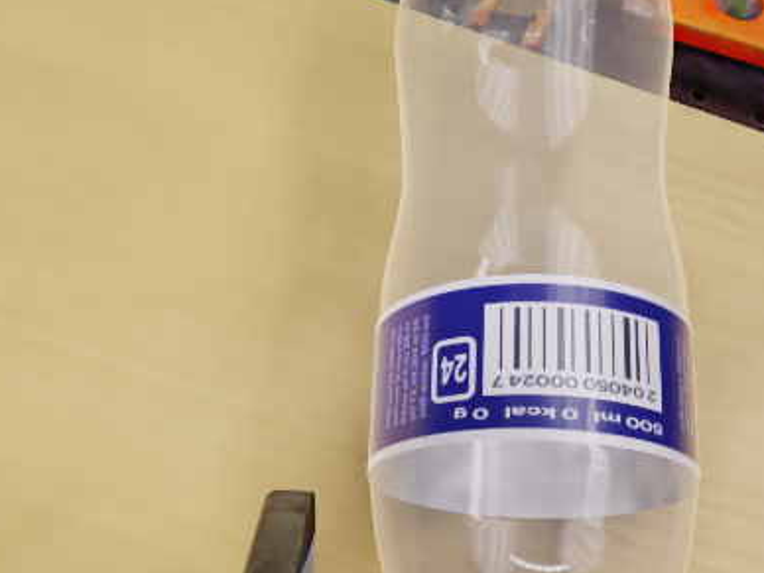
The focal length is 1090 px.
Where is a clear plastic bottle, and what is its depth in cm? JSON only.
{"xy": [538, 386], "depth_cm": 19.4}
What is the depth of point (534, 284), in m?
0.201
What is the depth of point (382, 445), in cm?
20.9
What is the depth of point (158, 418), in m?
0.253
